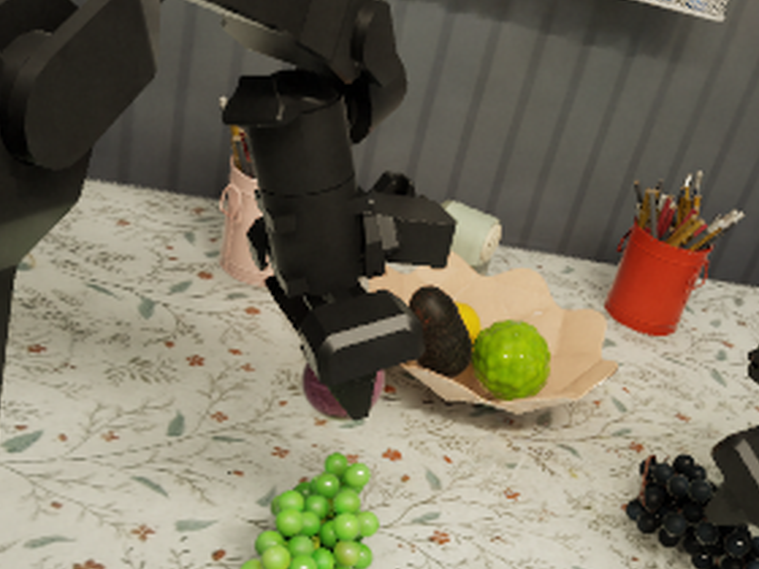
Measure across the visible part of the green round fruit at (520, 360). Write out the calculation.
Actual size ≈ 7.2 cm
Opposite edges: (471, 360), (550, 360)
Size in the image = 550 − 471 = 79 px
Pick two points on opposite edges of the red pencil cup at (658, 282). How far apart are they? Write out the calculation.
Actual size ≈ 8.9 cm
Opposite edges: (618, 268), (691, 294)
Size in the image = √((691 − 618)² + (294 − 268)²) = 77 px
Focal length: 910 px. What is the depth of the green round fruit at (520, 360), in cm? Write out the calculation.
Depth = focal length × actual size / size in the image = 910 × 7.2 / 79 = 82.9 cm
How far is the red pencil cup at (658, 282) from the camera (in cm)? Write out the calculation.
Depth = focal length × actual size / size in the image = 910 × 8.9 / 77 = 105.2 cm
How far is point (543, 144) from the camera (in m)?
1.162
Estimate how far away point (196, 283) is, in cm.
91.8
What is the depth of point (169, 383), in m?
0.773
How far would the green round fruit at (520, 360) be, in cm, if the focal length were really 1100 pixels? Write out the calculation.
Depth = focal length × actual size / size in the image = 1100 × 7.2 / 79 = 100.3 cm
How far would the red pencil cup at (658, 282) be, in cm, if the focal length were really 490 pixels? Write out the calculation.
Depth = focal length × actual size / size in the image = 490 × 8.9 / 77 = 56.6 cm
